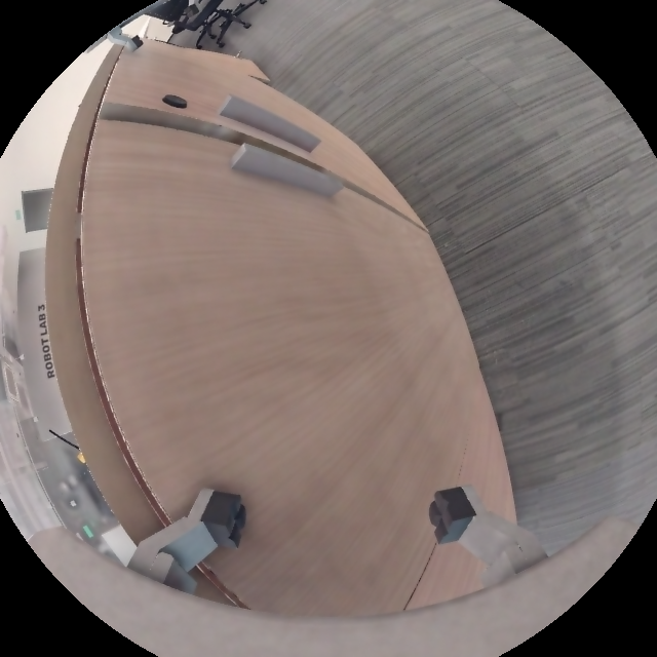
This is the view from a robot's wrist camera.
Prompt: Between point (120, 188) and point (338, 319), which is further from where the shot was taken?
Response: point (338, 319)

Prompt: Is point (182, 199) or point (574, 450) the nearer one?
Response: point (182, 199)

Prompt: Can you tell how far the cabinet door located at (189, 98) is from the camera? Report lengths in centimetres.
Response: 13.1

Prompt: Please tell me the depth of point (240, 315) as seen from the camera. Report lengths in centimetres.
Response: 12.6

Prompt: Find the depth of point (317, 301). Report lengths in centimetres.
Response: 17.8

